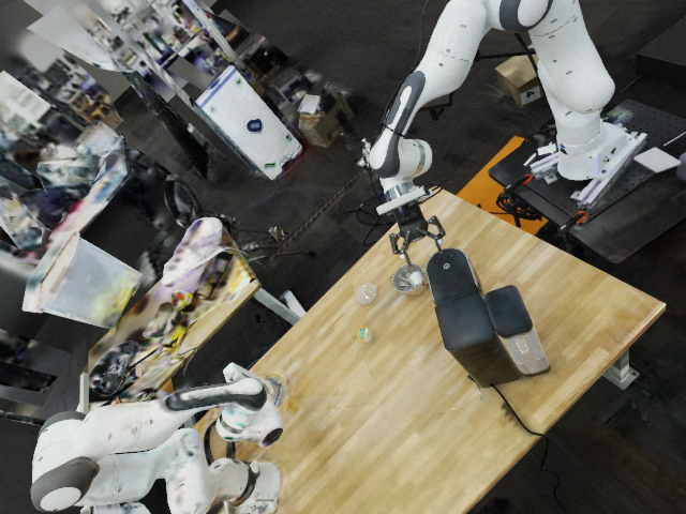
[request] Of the two, the black coffee maker seen at <492, 356> and the spot at pixel <343, 418>, which is closest to the camera?
[reply] the black coffee maker seen at <492, 356>
[request] Tell me which of the spot at pixel <372, 241> and the spot at pixel <387, 399> is more distant from the lens.
[reply] the spot at pixel <372, 241>
[request] How far away from the viewer does the water tank lid seen at <515, 311> sit? Measure in meters.
[reply] 0.87 m
[request] Between the spot at pixel <630, 438> and the spot at pixel <313, 292>, which is nearer the lens?
[reply] the spot at pixel <630, 438>
[request] Judging from the image, how far is the black coffee maker seen at <492, 356> from the water tank lid seen at <515, 311>? Measure in meters.
[reply] 0.14 m
[request] Depth estimate for the spot at pixel <644, 63>, please. Measure in meters.
[reply] 1.34 m
[request] Camera-to-spot at pixel <524, 142> range? Measure in meters.
[reply] 1.50 m
